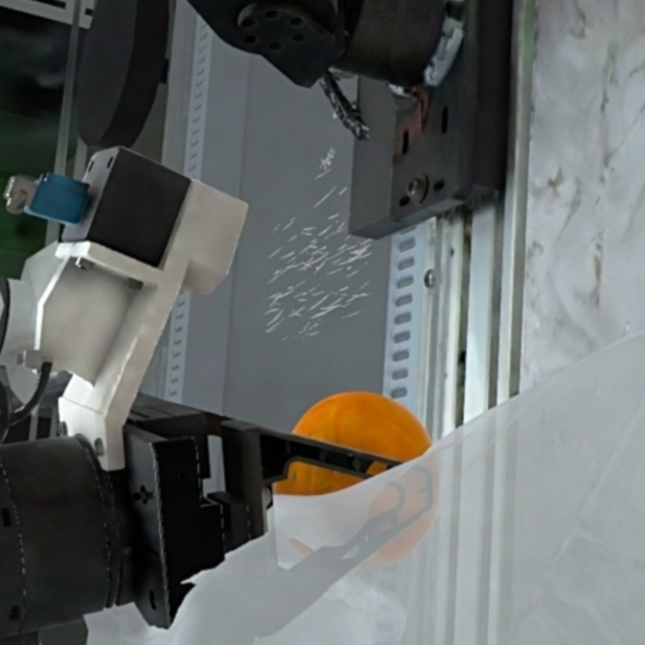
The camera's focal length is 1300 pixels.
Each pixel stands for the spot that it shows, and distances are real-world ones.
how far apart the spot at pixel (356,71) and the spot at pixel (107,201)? 33.2 centimeters
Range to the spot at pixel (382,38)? 67.2 centimeters
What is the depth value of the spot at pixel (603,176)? 60.2 centimeters
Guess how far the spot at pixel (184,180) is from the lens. 39.6 centimeters
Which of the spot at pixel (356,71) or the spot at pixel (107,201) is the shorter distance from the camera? The spot at pixel (107,201)
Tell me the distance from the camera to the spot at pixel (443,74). 68.7 centimeters
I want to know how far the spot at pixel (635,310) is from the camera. 56.7 centimeters
